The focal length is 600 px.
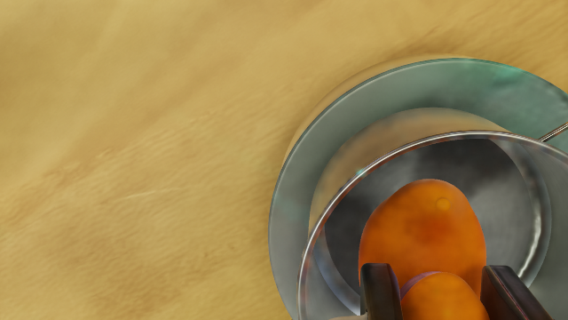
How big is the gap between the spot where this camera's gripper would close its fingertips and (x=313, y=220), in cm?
4.5

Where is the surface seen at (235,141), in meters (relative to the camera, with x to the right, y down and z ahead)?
(-0.023, -0.008, 0.279)

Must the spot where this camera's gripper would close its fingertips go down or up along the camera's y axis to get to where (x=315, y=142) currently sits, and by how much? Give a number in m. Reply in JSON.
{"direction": "up", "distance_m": 0.044}

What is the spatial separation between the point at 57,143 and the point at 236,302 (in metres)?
0.116

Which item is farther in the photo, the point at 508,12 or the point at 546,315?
the point at 508,12

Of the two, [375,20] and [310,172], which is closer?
[310,172]

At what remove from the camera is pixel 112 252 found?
296 millimetres

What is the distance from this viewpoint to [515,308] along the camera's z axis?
136mm

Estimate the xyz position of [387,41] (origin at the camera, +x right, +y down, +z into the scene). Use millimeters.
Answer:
(46, -52, 265)

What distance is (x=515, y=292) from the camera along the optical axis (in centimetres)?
14.2

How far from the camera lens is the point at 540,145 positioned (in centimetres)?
15.6

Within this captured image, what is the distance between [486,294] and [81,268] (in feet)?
0.694

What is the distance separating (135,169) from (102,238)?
4.0cm

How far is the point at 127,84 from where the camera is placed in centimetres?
27.7

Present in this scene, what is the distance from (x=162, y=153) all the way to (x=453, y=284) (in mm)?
173

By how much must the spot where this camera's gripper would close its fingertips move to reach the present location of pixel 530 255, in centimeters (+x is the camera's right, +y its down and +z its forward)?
(5.4, -0.1, 6.7)

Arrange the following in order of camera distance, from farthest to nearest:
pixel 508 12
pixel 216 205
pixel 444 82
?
pixel 216 205 > pixel 508 12 > pixel 444 82

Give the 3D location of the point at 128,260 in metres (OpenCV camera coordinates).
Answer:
(-0.077, 0.049, 0.296)

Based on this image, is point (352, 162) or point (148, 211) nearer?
point (352, 162)

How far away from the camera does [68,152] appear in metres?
0.286

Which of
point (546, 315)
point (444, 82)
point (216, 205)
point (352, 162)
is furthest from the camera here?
point (216, 205)

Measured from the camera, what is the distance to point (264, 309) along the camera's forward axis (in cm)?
29.7

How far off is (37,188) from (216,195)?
3.47 inches

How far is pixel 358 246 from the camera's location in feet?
0.769

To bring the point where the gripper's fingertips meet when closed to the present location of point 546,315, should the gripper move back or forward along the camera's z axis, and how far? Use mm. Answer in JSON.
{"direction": "back", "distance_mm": 32}

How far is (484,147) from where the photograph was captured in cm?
22.3

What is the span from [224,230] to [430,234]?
0.145m
